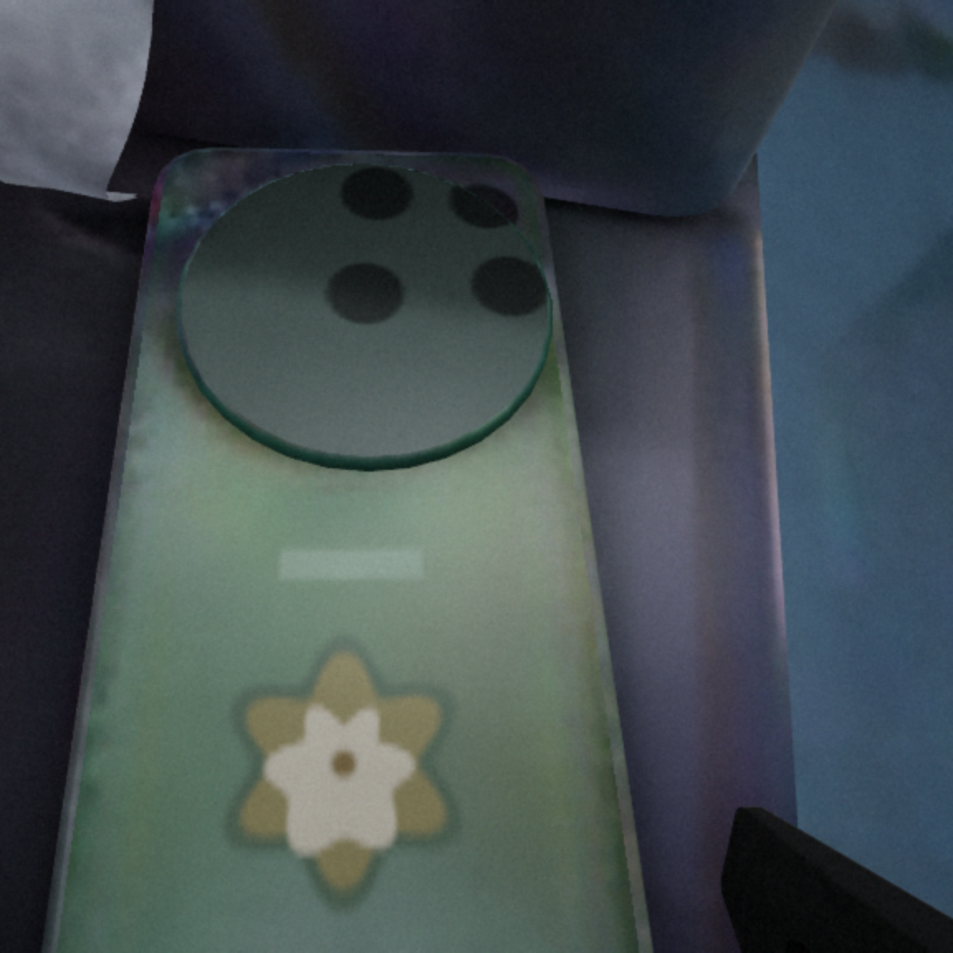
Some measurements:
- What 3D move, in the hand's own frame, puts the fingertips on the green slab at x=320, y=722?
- left 4 millimeters / up 11 millimeters / forward 12 millimeters
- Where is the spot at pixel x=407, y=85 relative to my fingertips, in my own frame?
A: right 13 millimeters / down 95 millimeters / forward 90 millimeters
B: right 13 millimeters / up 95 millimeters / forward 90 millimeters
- B: right 13 millimeters / up 95 millimeters / forward 90 millimeters
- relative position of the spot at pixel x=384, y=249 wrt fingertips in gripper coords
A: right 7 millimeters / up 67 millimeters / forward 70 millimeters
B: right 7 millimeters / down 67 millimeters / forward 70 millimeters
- A: right 7 millimeters / up 67 millimeters / forward 70 millimeters
